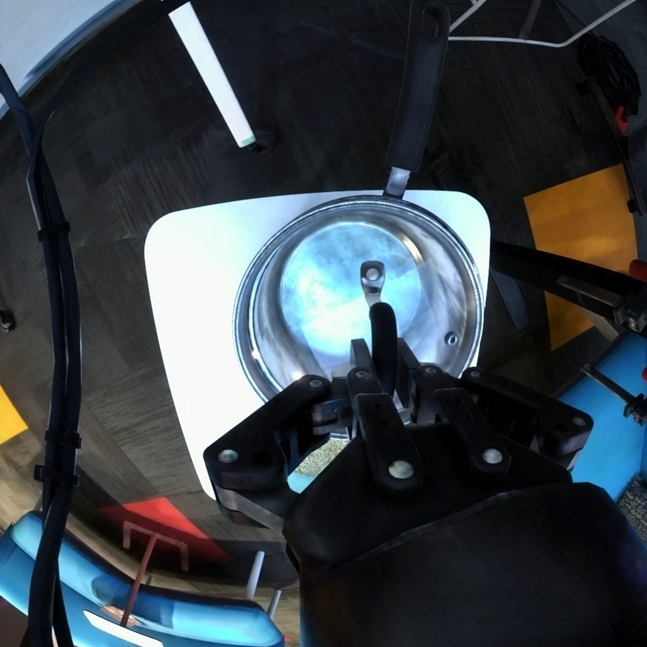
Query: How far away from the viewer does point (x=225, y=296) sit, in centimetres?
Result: Roughly 31.0 cm
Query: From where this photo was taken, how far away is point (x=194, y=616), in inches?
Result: Roughly 39.2 in
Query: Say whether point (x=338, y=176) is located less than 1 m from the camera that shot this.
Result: Yep
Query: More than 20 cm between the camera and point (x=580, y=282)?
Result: Yep
